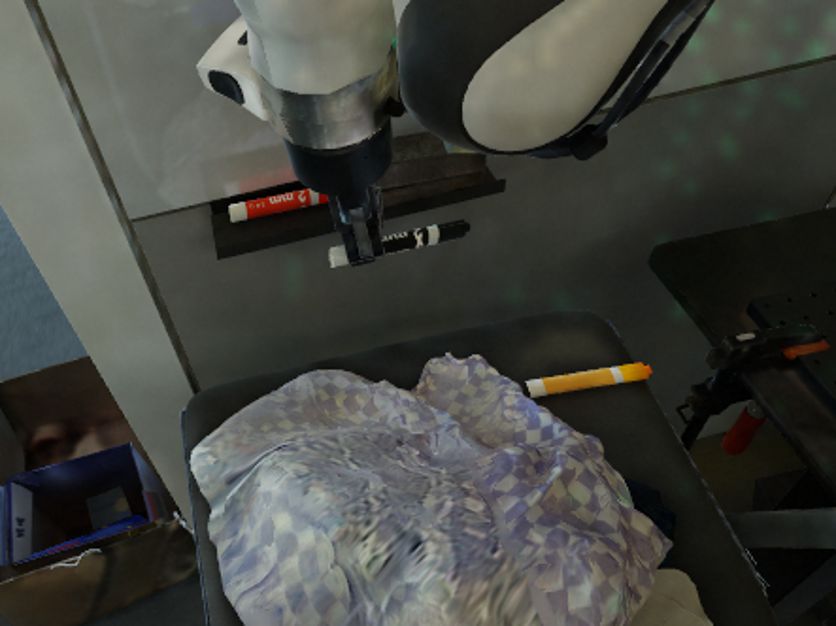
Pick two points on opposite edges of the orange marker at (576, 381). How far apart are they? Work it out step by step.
Actual span ≈ 9.6 cm
Edge pixels: (528, 389), (622, 374)
Span in the image = √((622 − 528)² + (389 − 374)²) = 95 px
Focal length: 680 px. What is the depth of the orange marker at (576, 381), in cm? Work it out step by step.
Distance from the camera = focal length × actual span / span in the image = 680 × 9.6 / 95 = 68.7 cm
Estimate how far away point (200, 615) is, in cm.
133.7
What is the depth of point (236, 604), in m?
0.569
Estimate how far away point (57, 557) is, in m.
1.201
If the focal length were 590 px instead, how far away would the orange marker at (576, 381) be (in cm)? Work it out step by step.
Distance from the camera = focal length × actual span / span in the image = 590 × 9.6 / 95 = 59.6 cm
